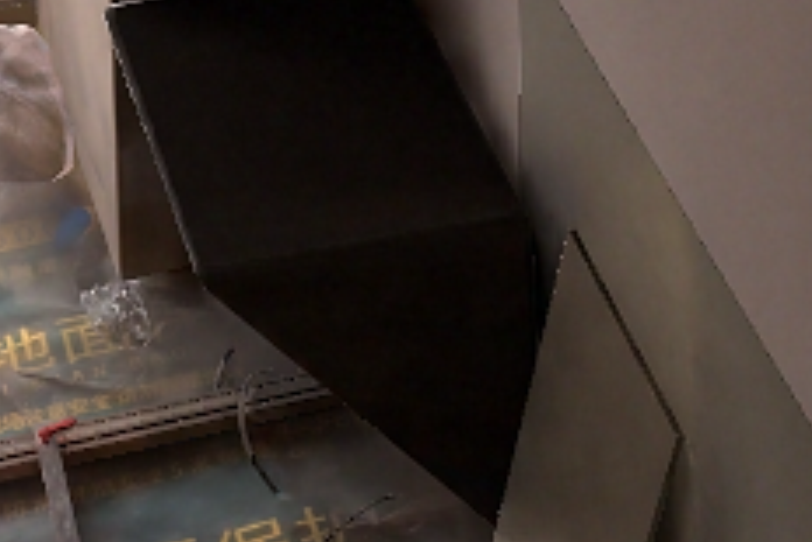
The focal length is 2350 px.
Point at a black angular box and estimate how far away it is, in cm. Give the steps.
Pixel: (365, 201)
Edge pixels: (224, 304), (500, 167)
Span in pixels = √((500 − 224)² + (304 − 167)²) = 308 px
Actual span ≈ 42.1 cm
Depth = focal length × actual span / span in pixels = 2350 × 42.1 / 308 = 321.2 cm
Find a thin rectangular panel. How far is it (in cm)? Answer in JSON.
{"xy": [558, 540], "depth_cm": 303.1}
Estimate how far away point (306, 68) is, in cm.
329.4
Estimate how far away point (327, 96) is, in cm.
324.4
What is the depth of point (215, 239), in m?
3.02
